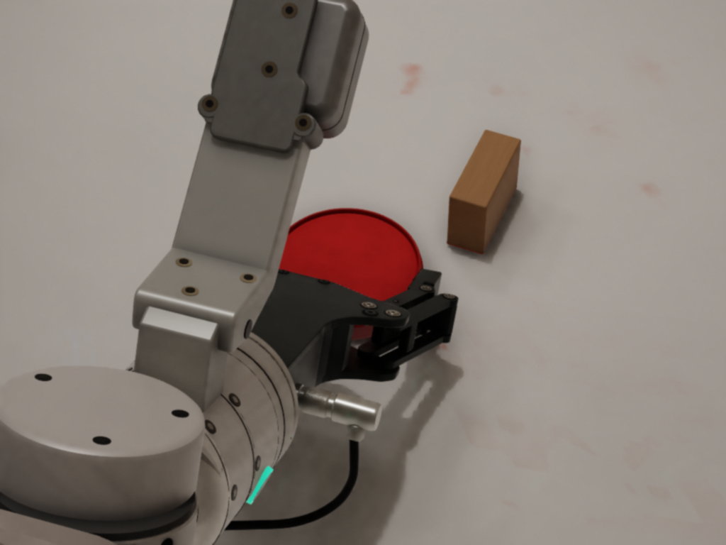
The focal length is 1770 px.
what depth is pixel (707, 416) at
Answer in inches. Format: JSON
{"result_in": 27.6}
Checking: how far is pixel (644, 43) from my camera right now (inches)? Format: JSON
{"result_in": 33.5}
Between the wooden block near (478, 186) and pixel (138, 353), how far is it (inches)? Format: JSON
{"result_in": 10.1}
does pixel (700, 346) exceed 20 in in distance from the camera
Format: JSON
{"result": true}
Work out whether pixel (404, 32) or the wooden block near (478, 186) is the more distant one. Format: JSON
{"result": "pixel (404, 32)"}
